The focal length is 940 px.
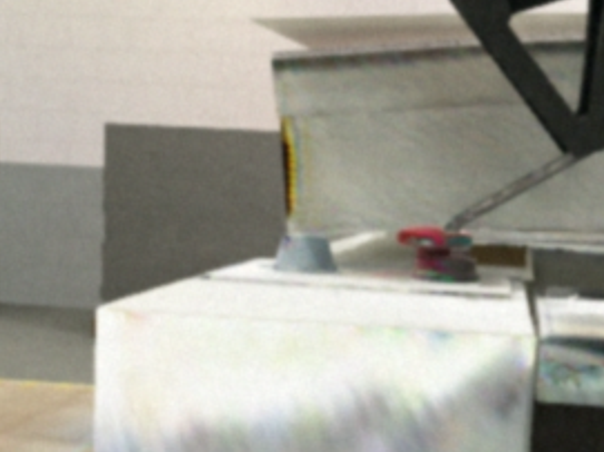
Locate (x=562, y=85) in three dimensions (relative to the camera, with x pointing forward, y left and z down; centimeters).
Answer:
(48.1, -13.6, -7.4)

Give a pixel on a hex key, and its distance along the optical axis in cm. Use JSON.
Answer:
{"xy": [515, 190], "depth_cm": 36.2}

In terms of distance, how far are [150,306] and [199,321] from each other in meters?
0.023

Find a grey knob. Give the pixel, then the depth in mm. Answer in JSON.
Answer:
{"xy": [304, 261], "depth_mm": 452}

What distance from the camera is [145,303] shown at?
0.340m

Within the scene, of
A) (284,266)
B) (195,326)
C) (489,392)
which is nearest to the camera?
(489,392)

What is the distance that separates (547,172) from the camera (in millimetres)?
358

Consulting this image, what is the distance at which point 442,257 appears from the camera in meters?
0.442

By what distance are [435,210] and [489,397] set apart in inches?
8.44

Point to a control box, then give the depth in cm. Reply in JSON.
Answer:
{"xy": [208, 388], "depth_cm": 32.2}

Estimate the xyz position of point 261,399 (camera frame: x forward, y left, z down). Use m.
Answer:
(0.318, 0.013, 0.058)

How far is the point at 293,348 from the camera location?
0.314 m

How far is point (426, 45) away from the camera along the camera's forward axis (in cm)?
49.3

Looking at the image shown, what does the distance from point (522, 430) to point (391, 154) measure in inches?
9.17

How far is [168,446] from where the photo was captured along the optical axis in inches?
12.83

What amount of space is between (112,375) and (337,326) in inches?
3.13

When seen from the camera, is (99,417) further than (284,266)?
No

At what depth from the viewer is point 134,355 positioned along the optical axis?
327 mm

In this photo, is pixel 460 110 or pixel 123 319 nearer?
pixel 123 319

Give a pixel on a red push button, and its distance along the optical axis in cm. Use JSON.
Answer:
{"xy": [424, 234], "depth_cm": 43.3}

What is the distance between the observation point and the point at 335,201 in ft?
1.686
